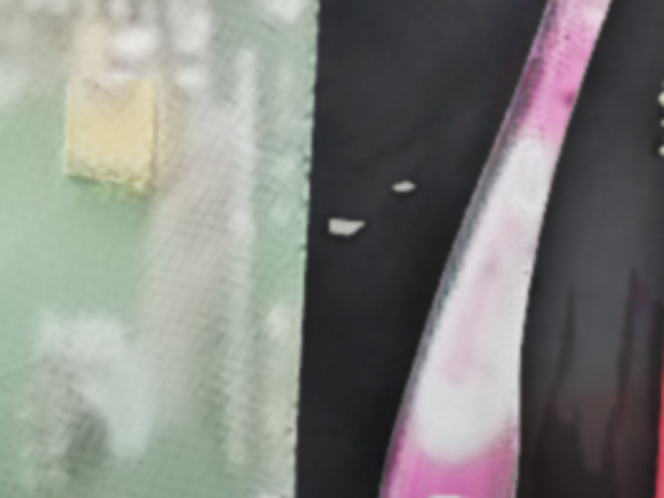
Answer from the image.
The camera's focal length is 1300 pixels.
What's the distance from my viewpoint to point (x=403, y=282)?
=> Estimated at 177 mm.
Measure the straight-line distance from the pink white toothbrush at (x=451, y=426) to point (x=225, y=84).
=> I get 77 mm.
Identify whichever of the pink white toothbrush at (x=451, y=426) and point (x=225, y=84) lies farther from the camera.
=> It's the pink white toothbrush at (x=451, y=426).
How far back from the lens is point (x=328, y=315)?
=> Depth: 176 mm.
Could you work out the distance between point (x=403, y=282) and point (x=328, y=315)?
=> Estimated: 11 mm.
Distance of point (x=74, y=127) from camera < 56 mm? (Y/N)
=> N
